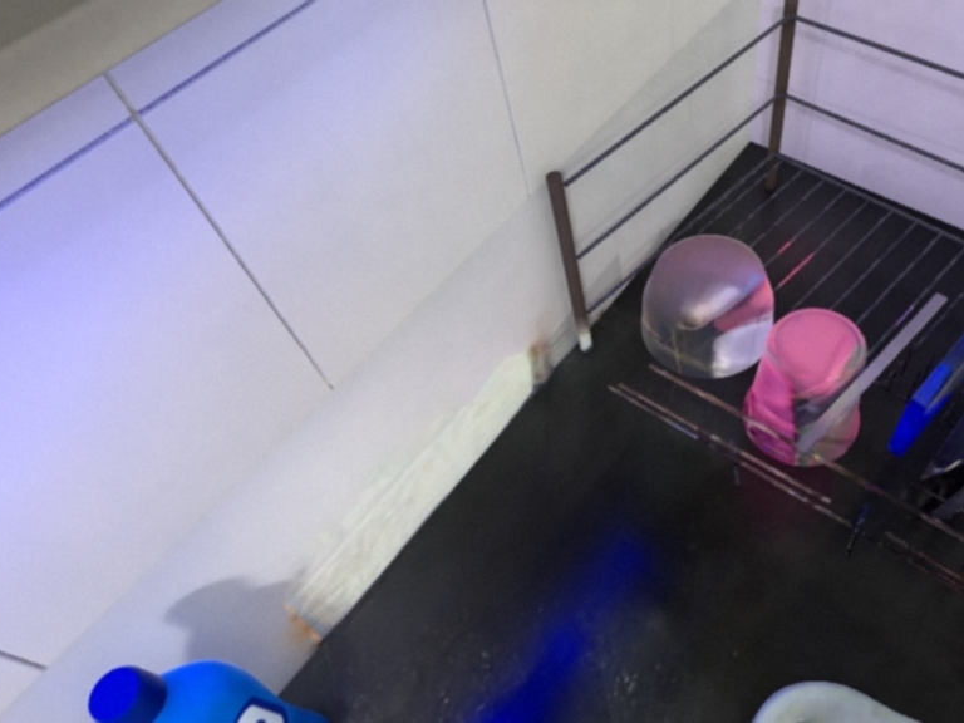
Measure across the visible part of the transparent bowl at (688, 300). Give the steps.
Physical size ≈ 11.8 cm
Edge pixels: (704, 379), (711, 234)
Size in the image = √((711 - 704)² + (379 - 234)²) = 145 px
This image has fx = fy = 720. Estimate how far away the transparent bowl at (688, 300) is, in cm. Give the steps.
Distance = focal length × physical size / size in the image = 720 × 11.8 / 145 = 58.6 cm
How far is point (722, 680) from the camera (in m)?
0.51
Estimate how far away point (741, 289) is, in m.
0.55
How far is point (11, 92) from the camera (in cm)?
19.0
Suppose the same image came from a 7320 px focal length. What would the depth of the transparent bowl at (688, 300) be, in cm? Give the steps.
Distance = focal length × physical size / size in the image = 7320 × 11.8 / 145 = 595.7 cm
